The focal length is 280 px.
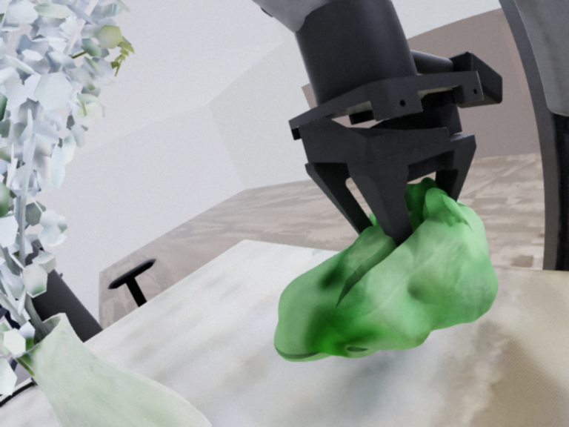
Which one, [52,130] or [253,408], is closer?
[52,130]

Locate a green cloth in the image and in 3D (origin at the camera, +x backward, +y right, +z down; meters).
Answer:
[357, 320], at (-0.111, 0.031, 0.046)

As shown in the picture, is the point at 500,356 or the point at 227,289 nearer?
the point at 500,356

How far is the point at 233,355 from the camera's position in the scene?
242mm

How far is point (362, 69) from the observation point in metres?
0.107

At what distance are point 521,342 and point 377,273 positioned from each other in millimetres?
131

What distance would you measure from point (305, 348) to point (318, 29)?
0.533ft

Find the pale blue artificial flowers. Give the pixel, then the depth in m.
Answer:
(38, 159), 0.077 m

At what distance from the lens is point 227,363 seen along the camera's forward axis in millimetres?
233

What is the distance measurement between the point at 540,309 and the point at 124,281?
1187 mm

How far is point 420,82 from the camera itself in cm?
8.5

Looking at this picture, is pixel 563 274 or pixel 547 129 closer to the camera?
pixel 563 274

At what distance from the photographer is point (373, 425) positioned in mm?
129

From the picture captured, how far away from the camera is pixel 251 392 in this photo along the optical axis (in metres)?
0.190

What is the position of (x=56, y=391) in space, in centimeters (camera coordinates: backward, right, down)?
(-7.7, -10.0, 7.8)

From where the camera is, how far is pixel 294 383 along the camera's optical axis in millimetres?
186

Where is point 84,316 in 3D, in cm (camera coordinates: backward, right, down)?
(-74.4, -67.7, 34.8)

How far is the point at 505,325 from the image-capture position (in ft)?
0.474
